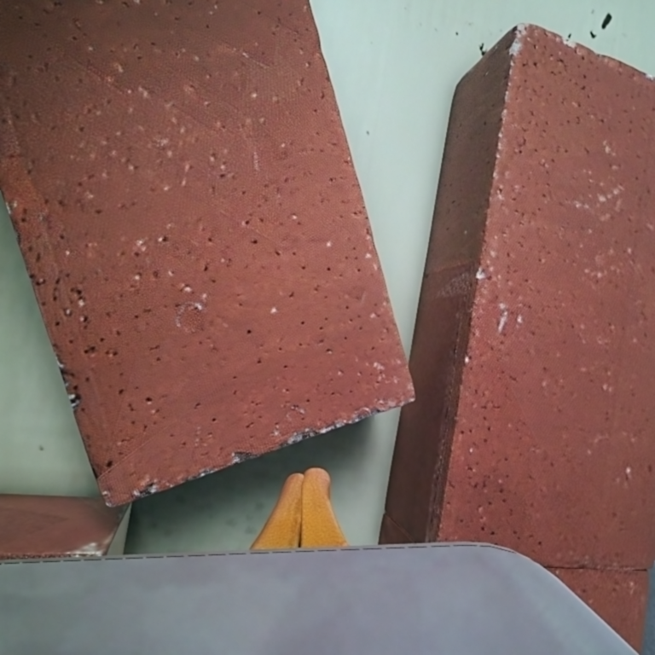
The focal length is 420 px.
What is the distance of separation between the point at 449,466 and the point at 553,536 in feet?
0.20

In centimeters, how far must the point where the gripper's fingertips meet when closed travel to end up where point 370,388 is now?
4.6

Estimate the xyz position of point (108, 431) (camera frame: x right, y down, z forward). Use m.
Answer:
(-0.073, 0.035, 0.141)

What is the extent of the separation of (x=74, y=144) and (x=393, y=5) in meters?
0.18

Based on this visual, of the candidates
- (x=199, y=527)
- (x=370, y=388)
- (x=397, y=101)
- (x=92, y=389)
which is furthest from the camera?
(x=397, y=101)

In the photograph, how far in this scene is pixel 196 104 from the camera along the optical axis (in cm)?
14.9

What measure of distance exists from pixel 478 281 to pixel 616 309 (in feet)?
0.24

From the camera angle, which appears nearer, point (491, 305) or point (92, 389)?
point (92, 389)

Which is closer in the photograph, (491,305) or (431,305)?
(491,305)

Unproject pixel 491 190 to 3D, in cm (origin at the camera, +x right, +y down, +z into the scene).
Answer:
(7.0, -5.9, 18.0)

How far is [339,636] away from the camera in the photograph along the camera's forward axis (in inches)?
0.75

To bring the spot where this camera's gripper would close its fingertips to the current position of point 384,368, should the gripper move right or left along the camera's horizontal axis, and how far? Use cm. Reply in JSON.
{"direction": "right", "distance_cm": 3.0}

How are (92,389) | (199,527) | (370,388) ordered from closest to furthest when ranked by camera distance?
(92,389), (370,388), (199,527)

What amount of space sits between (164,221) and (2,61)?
0.223 feet

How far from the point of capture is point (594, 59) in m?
0.20

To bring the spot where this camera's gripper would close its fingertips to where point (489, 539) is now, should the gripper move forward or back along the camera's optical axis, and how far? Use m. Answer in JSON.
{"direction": "forward", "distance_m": 0.031}

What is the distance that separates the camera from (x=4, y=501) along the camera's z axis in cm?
16.8

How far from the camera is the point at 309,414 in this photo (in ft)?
0.52

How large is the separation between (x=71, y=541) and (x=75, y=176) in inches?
4.88

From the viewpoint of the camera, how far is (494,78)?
0.19 m

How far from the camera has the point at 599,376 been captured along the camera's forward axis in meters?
0.19

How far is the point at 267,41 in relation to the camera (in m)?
0.16

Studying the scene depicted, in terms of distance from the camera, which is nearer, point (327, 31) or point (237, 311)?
point (237, 311)

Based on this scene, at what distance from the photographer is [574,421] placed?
19.0 cm

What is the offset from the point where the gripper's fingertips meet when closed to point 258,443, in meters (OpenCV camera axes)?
(-0.018, -0.016, 0.007)

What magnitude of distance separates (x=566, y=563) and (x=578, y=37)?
295 millimetres

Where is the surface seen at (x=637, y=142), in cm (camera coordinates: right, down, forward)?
(14.9, -8.9, 20.2)
